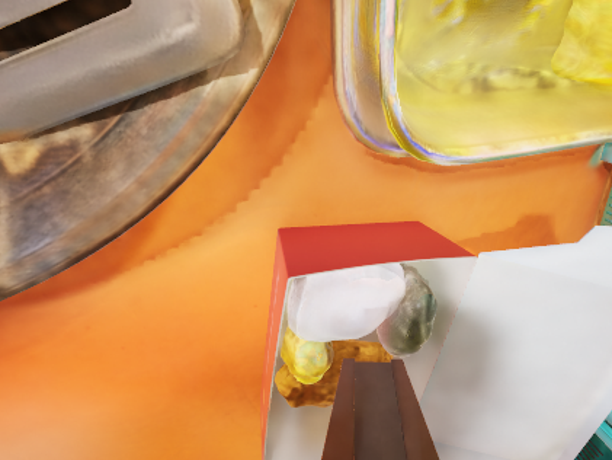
The vector from the surface at <447, 137> to the slotted spatula seen at <115, 51> has a length of 5.1 inches.
Seen from the camera, the slotted spatula seen at <115, 51> lies at a depth of 4.1 inches.
The surface at <420, 16> has a depth from the camera of 6.2 inches.
Looking through the camera, the surface at <21, 26> is about 4.5 inches away.
The distance from the camera to the surface at <385, 419> is 4.1 inches.
Between the surface at <471, 414> and the surface at <447, 137>, the one that comes first in depth is the surface at <447, 137>.
Seen from the camera, the surface at <567, 106> lies at a depth of 7.1 inches.
